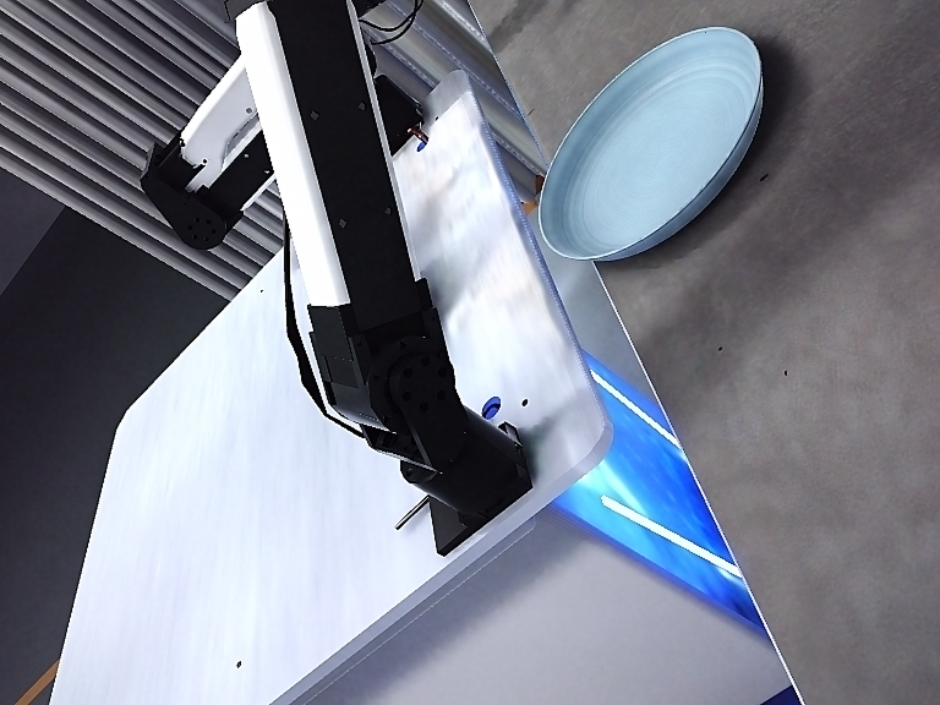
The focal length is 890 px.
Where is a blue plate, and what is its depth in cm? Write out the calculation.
Pixel: (677, 160)
Endpoints: (552, 249), (755, 46)
Size in pixels = sqrt((755 - 552)^2 + (249 - 46)^2) = 287 px
Real size ≈ 19.6 cm
Distance = focal length * real size / size in pixels = 890 * 19.6 / 287 = 60.8 cm
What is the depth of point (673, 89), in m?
0.681
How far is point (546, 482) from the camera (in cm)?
56.6
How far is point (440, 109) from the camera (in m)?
1.037
